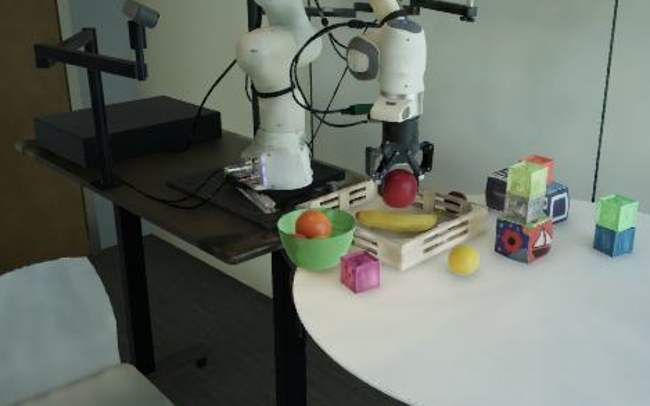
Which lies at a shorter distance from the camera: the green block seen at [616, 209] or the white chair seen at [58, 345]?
The green block.

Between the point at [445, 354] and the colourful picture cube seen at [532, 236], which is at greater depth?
The colourful picture cube seen at [532, 236].

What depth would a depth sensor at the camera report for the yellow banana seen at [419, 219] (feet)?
5.1 ft.

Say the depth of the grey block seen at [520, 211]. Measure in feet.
4.7 ft.

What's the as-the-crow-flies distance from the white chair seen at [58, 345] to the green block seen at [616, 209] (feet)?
5.1 ft.

